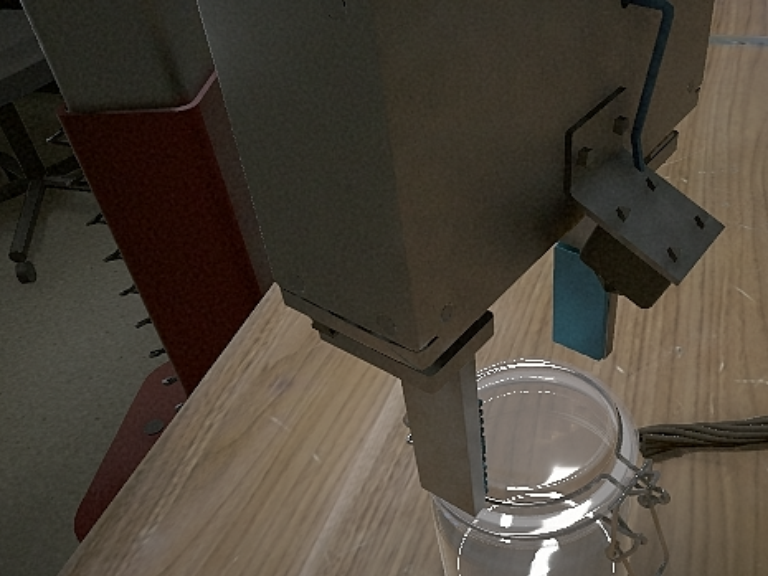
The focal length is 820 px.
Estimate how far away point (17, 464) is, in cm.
159.7
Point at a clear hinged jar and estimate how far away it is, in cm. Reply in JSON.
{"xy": [504, 573], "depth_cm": 29.4}
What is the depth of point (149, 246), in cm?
86.0
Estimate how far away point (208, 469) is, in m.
0.406
